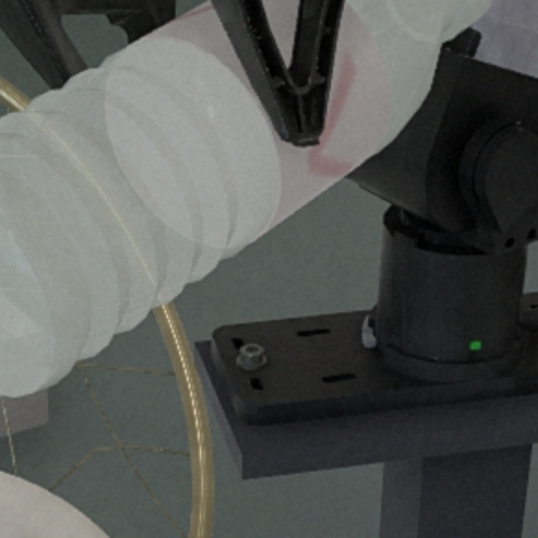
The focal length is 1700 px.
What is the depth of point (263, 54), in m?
0.46
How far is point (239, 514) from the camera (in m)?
1.86
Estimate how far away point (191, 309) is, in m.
2.25
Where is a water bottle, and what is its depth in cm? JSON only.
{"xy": [180, 174], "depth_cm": 43.9}
